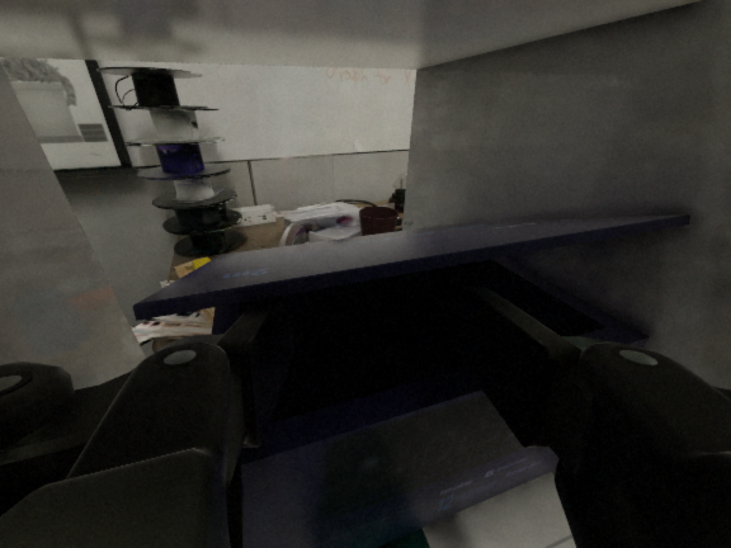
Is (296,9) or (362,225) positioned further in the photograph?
(362,225)

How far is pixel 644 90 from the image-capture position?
0.394ft

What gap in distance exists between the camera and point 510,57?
0.17m

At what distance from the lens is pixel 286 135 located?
0.94 m

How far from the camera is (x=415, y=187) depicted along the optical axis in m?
0.28

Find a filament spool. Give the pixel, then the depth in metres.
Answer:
[192, 194], 0.683 metres

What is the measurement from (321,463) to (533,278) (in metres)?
0.15

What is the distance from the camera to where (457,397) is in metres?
0.10

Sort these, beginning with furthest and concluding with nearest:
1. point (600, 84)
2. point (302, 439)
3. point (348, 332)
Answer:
point (348, 332) → point (600, 84) → point (302, 439)

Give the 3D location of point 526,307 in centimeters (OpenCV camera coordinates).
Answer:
(9.0, 1.9, 17.2)

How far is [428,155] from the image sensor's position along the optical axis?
0.839 feet

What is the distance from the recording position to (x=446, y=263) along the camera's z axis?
7.9 cm

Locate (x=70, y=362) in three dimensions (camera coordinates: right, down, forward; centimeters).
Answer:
(-19.8, 5.9, 17.7)

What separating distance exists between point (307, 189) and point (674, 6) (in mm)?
1035

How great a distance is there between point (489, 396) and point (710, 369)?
109 mm

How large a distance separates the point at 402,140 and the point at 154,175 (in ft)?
2.86

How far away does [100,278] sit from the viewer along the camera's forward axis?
22.5cm

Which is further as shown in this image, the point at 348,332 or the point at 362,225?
the point at 362,225
